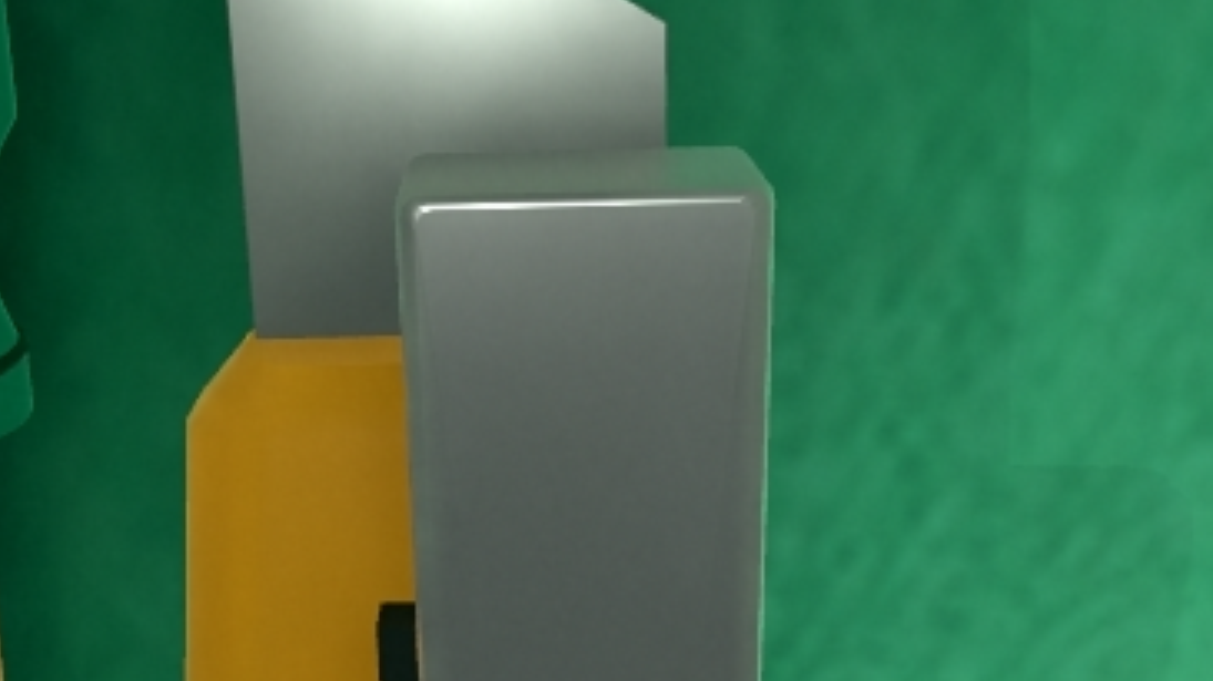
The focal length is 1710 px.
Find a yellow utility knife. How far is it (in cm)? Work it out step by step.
Location: (440, 489)
Endpoints: (186, 599), (764, 602)
Size in the image = √((764 - 186)² + (602 - 599)²) = 578 px
Real size ≈ 2.5 cm
Depth = focal length × real size / size in the image = 1710 × 2.5 / 578 = 7.4 cm
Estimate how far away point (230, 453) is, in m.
0.07
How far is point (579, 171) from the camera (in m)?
0.07
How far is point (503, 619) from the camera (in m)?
0.07
